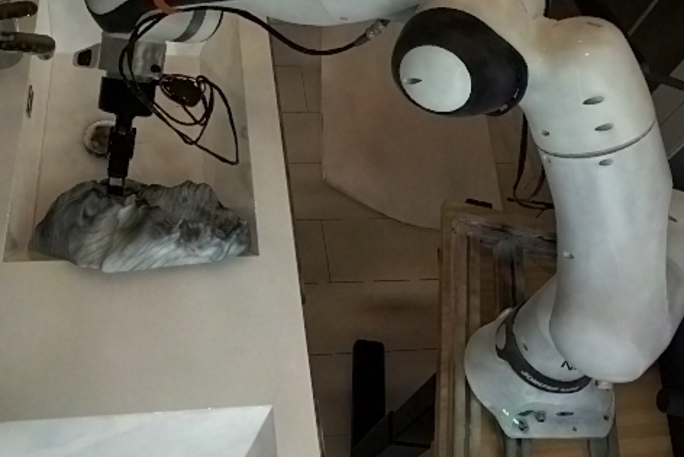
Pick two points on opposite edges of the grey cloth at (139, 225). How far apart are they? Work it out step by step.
Real size ~ 29.1 cm
Endpoints: (36, 225), (248, 225)
Size in the image = 248 - 36 = 212 px
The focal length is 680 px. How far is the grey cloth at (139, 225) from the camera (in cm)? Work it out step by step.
Distance = focal length * real size / size in the image = 680 * 29.1 / 212 = 93.3 cm
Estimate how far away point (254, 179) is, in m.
0.988
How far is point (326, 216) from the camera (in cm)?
200.0
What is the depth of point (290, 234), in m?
0.945
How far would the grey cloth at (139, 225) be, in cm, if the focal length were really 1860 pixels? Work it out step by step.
Distance = focal length * real size / size in the image = 1860 * 29.1 / 212 = 255.3 cm
